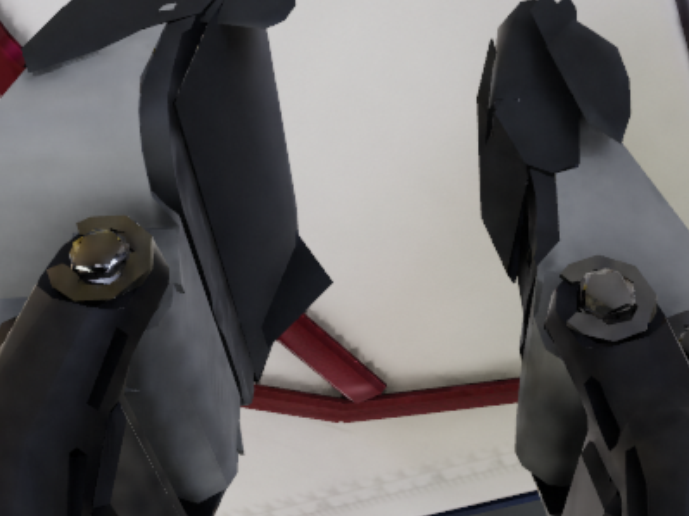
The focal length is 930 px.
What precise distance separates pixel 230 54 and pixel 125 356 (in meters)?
0.03

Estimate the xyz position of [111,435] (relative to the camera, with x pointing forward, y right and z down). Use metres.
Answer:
(0.076, -0.018, 0.014)

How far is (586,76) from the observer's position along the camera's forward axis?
10.2cm

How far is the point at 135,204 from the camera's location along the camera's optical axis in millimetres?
86

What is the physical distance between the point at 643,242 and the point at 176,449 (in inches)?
2.08

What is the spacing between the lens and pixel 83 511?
71 millimetres

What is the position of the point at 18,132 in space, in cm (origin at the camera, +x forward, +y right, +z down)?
(8.4, -2.9, -1.2)

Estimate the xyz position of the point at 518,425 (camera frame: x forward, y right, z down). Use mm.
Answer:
(104, 19, 18)

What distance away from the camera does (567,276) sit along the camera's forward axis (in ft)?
0.28

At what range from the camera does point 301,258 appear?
0.431 ft

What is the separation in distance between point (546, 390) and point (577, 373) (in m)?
0.01

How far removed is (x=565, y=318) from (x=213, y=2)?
0.04m

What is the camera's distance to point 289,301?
0.13 meters

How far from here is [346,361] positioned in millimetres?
324

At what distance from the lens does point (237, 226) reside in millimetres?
108

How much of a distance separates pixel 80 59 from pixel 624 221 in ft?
0.19

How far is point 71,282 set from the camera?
79mm
